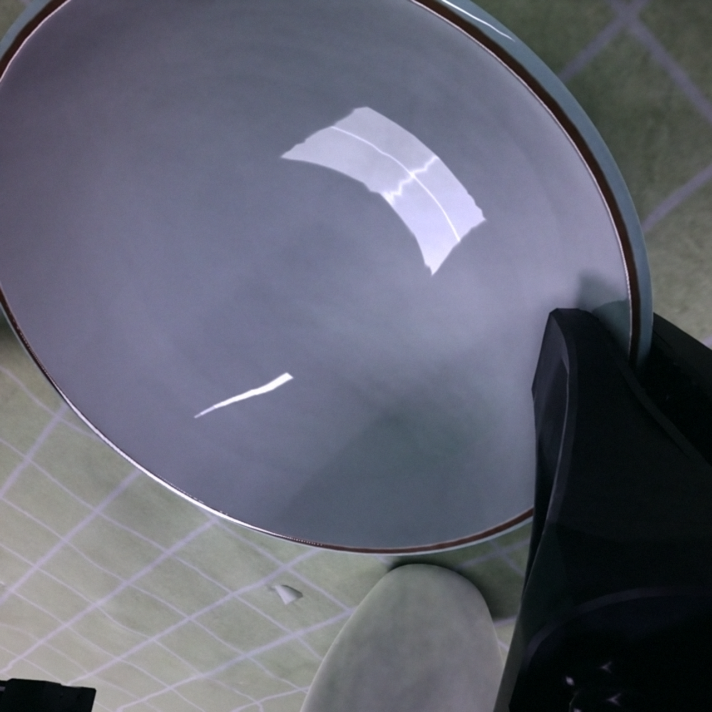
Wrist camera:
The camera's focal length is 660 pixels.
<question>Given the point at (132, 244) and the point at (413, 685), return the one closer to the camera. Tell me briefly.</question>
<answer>That would be the point at (132, 244).</answer>
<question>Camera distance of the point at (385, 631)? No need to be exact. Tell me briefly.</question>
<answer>9 inches.</answer>
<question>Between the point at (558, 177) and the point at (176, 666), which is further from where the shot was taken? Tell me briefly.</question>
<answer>It's the point at (176, 666).</answer>
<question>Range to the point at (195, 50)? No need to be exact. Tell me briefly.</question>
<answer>It's 5 inches away.</answer>
